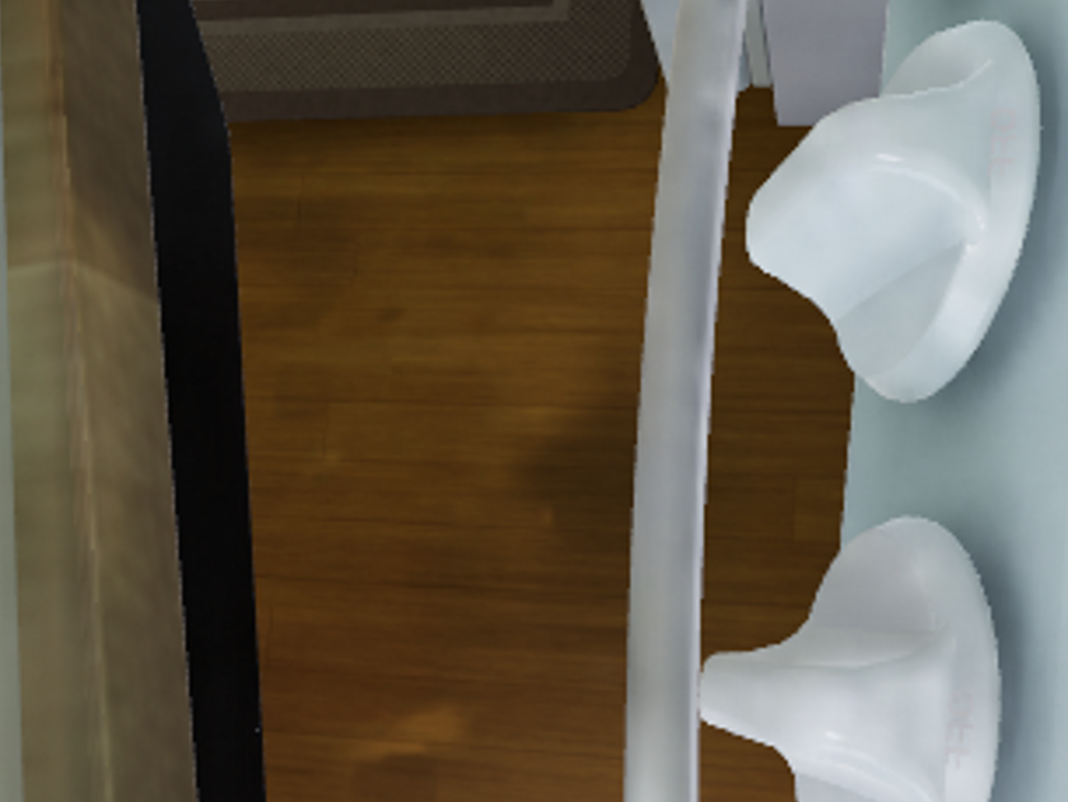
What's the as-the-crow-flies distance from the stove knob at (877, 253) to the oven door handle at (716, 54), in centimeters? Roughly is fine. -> ~13 cm
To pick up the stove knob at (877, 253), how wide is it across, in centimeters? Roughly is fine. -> ~3 cm
